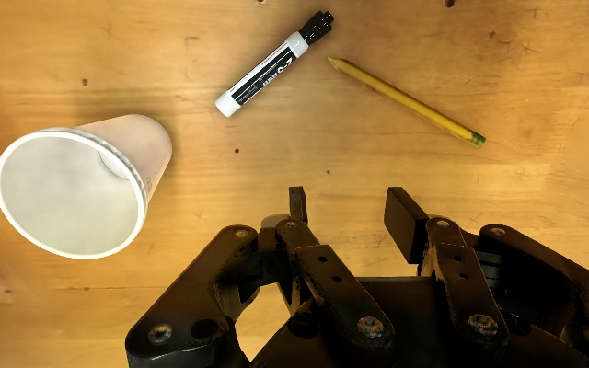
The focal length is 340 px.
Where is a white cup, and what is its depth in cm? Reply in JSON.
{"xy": [101, 207], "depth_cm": 27.6}
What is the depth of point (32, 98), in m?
0.30
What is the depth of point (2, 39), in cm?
28.1
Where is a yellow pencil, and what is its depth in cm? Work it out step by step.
Location: (471, 139)
Opposite edges: (327, 57), (483, 143)
Span in pixels = √((483 − 327)² + (143 − 57)²) = 178 px
Actual span ≈ 17.4 cm
Depth = focal length × actual span ÷ span in pixels = 340 × 17.4 ÷ 178 = 33.2 cm
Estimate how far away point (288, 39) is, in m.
0.28
